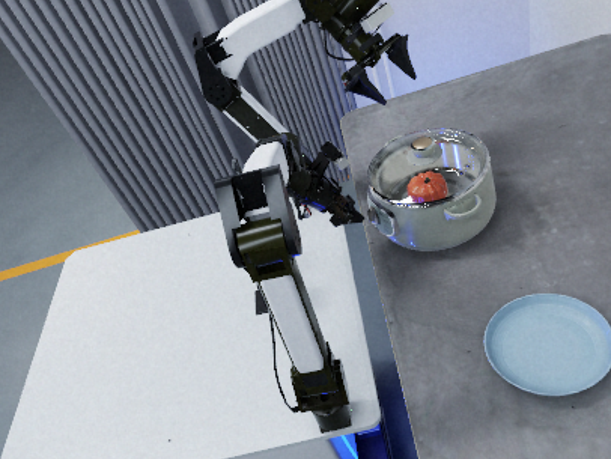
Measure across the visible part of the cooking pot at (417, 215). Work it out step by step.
True size ≈ 24.4 cm
Edges: (374, 226), (496, 197)
Size in the image = sqrt((496 - 374)^2 + (226 - 197)^2) = 125 px
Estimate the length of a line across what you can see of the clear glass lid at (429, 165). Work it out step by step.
True size ≈ 23.5 cm
Edges: (370, 186), (486, 147)
Size in the image = sqrt((486 - 370)^2 + (186 - 147)^2) = 122 px
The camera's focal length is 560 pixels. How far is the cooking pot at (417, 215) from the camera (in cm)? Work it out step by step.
Depth = focal length * true size / size in the image = 560 * 24.4 / 125 = 109.3 cm
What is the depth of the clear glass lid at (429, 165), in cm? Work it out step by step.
Depth = focal length * true size / size in the image = 560 * 23.5 / 122 = 107.9 cm
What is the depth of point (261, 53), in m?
2.113
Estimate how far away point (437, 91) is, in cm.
153.2
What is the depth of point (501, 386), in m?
0.903
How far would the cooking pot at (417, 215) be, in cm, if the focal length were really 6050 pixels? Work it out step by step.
Depth = focal length * true size / size in the image = 6050 * 24.4 / 125 = 1181.0 cm
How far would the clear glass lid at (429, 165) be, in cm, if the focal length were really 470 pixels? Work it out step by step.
Depth = focal length * true size / size in the image = 470 * 23.5 / 122 = 90.5 cm
